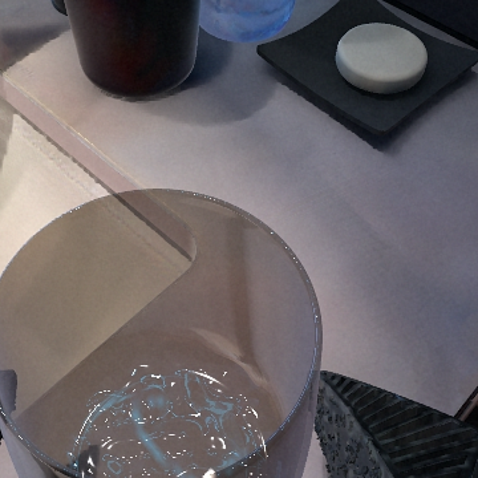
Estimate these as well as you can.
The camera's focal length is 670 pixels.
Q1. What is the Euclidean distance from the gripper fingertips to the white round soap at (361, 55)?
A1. 0.203 metres

